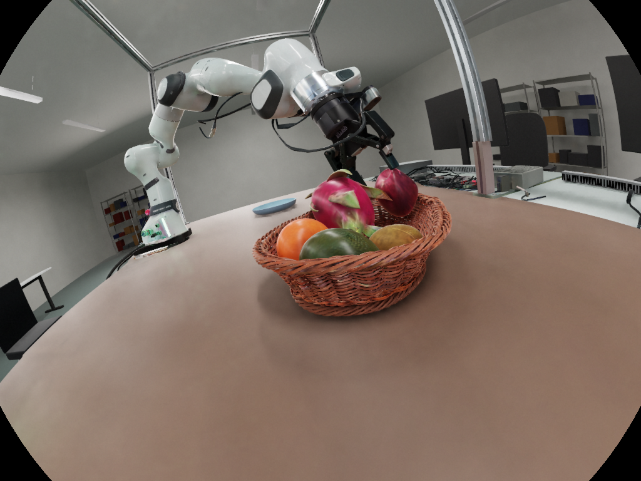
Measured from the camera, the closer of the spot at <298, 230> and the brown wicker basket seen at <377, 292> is the brown wicker basket seen at <377, 292>.
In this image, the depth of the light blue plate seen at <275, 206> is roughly 96 centimetres.
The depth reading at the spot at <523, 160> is 148 centimetres.
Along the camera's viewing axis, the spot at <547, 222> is 32 centimetres out.
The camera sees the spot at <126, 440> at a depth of 11 centimetres.
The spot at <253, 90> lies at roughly 44 centimetres from the camera.
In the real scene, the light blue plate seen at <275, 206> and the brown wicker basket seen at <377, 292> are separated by 79 centimetres, point to point.
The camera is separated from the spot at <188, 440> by 12 centimetres.
